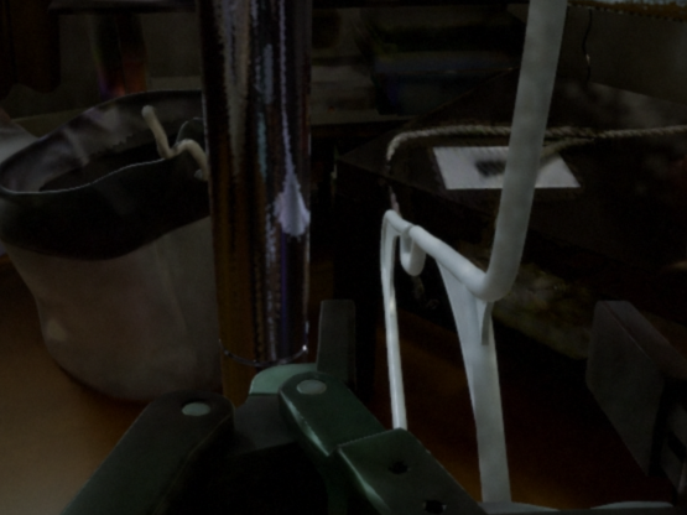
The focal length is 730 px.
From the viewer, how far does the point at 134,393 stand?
121.8 centimetres

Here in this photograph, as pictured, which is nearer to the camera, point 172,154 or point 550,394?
point 172,154

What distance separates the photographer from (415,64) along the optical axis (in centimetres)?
151.5

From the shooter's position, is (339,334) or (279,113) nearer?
(339,334)

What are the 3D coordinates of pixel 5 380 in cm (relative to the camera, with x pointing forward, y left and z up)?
(125.7, 57.4, -20.9)

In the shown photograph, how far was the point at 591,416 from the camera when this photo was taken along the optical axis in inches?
48.11

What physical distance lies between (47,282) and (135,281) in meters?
0.128

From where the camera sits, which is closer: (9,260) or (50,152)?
(50,152)

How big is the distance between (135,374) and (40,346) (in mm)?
257

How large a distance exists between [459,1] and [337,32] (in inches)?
12.21

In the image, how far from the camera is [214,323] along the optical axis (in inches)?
47.69

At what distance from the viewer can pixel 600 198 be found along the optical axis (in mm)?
929

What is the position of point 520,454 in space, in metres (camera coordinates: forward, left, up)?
(1.147, -0.279, -0.311)

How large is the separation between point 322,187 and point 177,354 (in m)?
0.616

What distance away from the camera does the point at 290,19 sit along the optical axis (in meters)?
0.163

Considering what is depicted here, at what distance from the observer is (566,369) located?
1008 mm

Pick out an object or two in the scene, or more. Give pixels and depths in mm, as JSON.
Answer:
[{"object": "white paper card", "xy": [488, 170], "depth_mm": 981}, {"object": "white clothes hanger", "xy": [541, 37], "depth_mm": 125}]

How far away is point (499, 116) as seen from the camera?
114.8 centimetres
